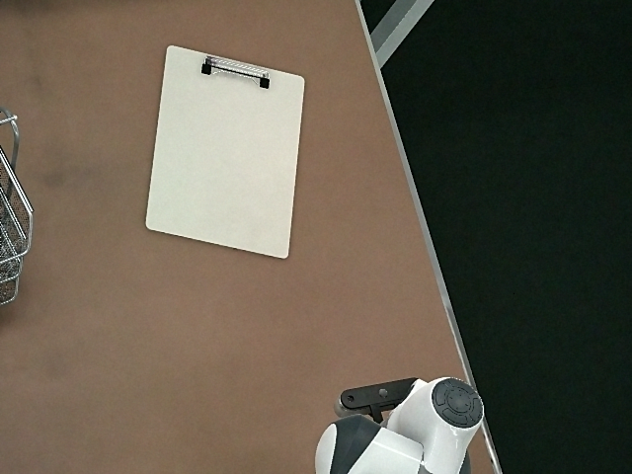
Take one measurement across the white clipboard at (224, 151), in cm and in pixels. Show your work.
True size ≈ 22.1 cm
Edges: (155, 143), (297, 160)
Size in the image = √((297 − 155)² + (160 − 143)²) = 143 px
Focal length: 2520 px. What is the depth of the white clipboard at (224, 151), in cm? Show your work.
Distance = focal length × true size / size in the image = 2520 × 22.1 / 143 = 389.5 cm
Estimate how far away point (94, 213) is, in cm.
365.1
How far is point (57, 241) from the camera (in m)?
3.62
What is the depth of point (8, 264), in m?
3.56
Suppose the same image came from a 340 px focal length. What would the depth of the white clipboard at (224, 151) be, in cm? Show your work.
Distance = focal length × true size / size in the image = 340 × 22.1 / 143 = 52.5 cm
